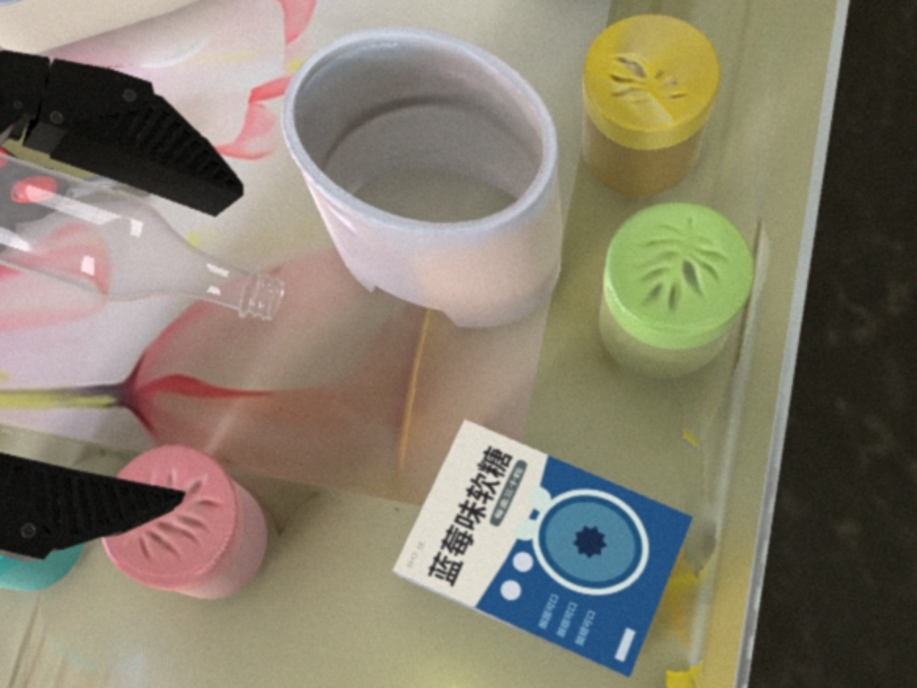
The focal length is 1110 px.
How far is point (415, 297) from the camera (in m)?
0.554
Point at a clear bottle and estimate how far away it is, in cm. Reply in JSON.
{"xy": [84, 244], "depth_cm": 56.5}
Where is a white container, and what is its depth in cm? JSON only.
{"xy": [350, 120], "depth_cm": 55.3}
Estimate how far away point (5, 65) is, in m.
0.365
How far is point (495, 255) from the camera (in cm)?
48.8
